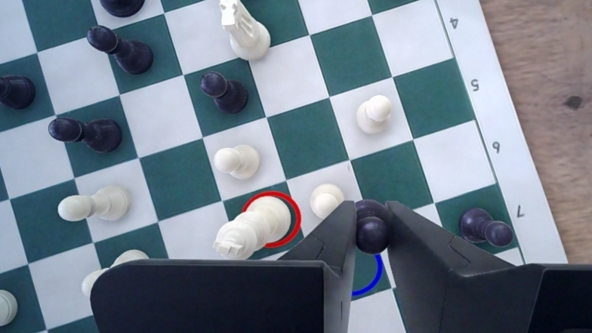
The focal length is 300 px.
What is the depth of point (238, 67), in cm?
17.6
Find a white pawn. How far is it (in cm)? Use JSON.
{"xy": [97, 205], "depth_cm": 15.7}
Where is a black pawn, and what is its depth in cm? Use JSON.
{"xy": [89, 132], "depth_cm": 15.8}
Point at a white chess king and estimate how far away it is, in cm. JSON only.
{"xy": [238, 242], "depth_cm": 11.4}
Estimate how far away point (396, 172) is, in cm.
17.4
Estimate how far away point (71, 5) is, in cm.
17.6
